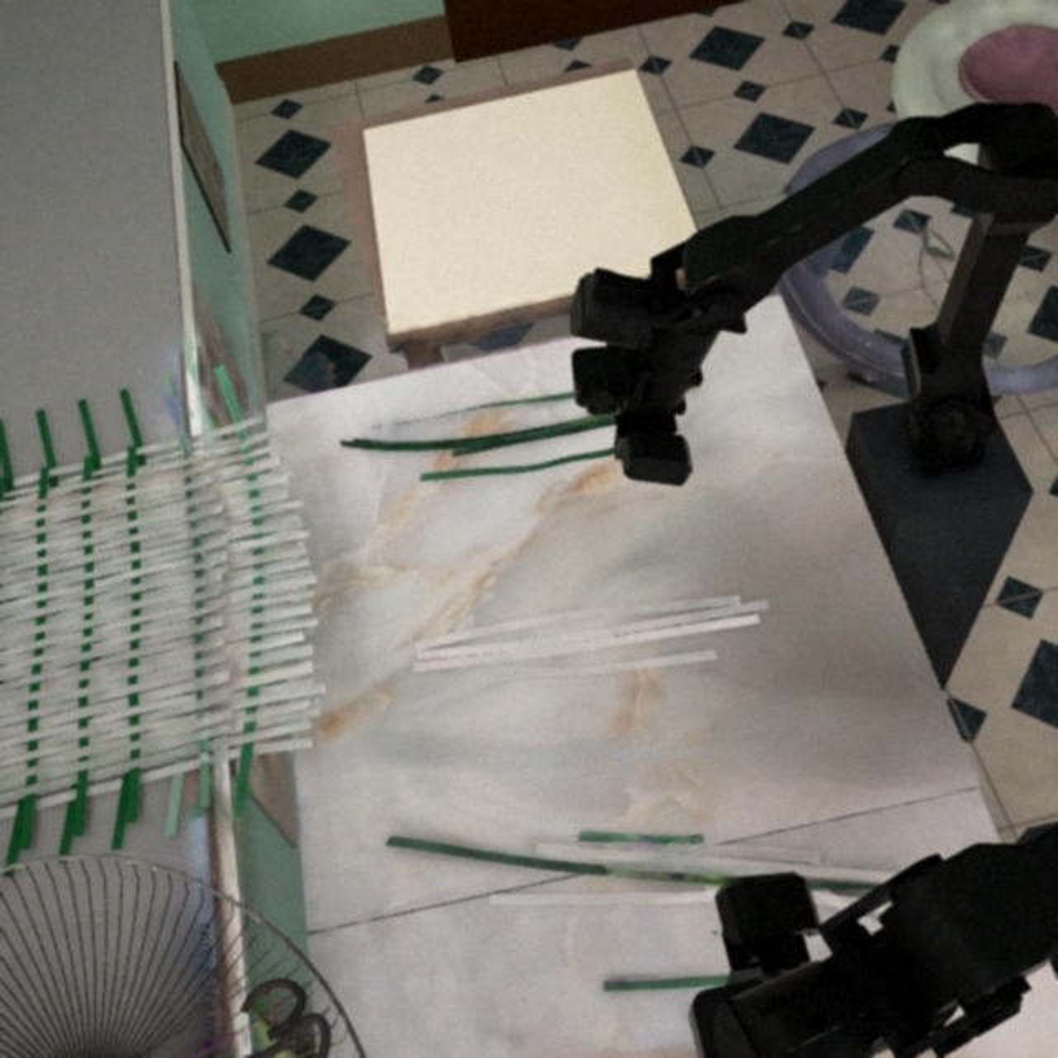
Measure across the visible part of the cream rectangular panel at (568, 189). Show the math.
Physical size ≈ 40.1 cm
Opposite edges: (376, 232), (672, 166)
Size in the image = √((672 − 376)² + (232 − 166)²) = 303 px
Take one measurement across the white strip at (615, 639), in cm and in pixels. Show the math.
Physical size ≈ 33.7 cm
Opposite edges: (413, 668), (758, 619)
Size in the image = √((758 − 413)² + (668 − 619)²) = 348 px
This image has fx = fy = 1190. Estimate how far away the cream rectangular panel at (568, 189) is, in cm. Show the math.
Distance from the camera = focal length × physical size ÷ size in the image = 1190 × 40.1 ÷ 303 = 157.5 cm
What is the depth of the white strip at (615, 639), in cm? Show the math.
Distance from the camera = focal length × physical size ÷ size in the image = 1190 × 33.7 ÷ 348 = 115.2 cm
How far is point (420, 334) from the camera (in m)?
1.474
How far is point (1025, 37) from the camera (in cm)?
181.7
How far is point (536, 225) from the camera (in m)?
1.546
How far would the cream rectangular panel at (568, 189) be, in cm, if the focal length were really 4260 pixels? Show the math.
Distance from the camera = focal length × physical size ÷ size in the image = 4260 × 40.1 ÷ 303 = 563.8 cm
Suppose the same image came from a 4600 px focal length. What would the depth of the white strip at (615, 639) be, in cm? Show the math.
Distance from the camera = focal length × physical size ÷ size in the image = 4600 × 33.7 ÷ 348 = 445.5 cm
